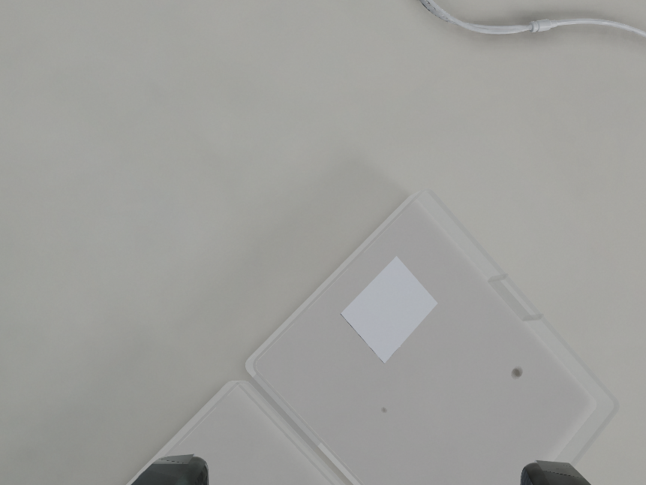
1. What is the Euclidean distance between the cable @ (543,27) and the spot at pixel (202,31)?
Roughly 136 mm.
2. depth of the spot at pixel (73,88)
Roughly 311 mm.
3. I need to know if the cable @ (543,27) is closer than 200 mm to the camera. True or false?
False.
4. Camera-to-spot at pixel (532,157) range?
Roughly 363 mm.
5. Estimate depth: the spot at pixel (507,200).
Roughly 358 mm.
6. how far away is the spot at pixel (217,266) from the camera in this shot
Roughly 319 mm.
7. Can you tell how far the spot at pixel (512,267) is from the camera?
Roughly 355 mm.
